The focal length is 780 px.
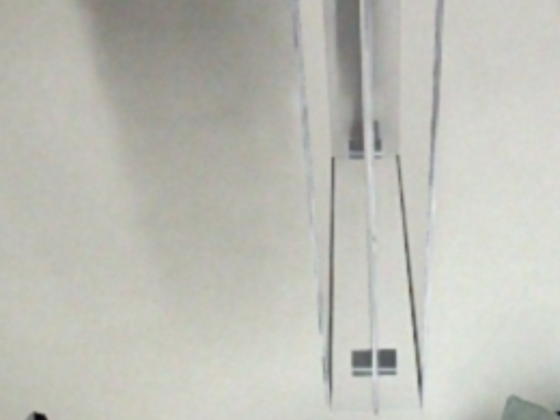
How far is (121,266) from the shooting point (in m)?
0.289

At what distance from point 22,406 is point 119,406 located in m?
0.040

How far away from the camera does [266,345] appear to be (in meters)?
0.311

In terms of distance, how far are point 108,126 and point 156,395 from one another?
0.130 metres

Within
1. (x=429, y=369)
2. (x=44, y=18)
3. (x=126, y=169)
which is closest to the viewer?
(x=44, y=18)

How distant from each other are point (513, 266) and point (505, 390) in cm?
7.2

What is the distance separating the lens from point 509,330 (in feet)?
0.979

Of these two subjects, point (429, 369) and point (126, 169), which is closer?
point (126, 169)

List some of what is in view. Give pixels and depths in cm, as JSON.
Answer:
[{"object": "sign", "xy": [362, 29], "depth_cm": 11.7}]

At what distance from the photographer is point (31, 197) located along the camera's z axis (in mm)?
272

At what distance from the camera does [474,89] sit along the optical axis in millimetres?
235

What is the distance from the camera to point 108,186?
26.7 centimetres

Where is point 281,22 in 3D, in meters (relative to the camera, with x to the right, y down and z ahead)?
(0.001, -0.053, 0.227)

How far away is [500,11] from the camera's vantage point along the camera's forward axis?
220 mm

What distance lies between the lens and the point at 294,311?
11.73 inches

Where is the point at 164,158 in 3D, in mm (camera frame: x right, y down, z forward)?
(-36, -16, 259)

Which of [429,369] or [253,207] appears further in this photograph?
[429,369]

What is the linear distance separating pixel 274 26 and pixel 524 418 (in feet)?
0.519
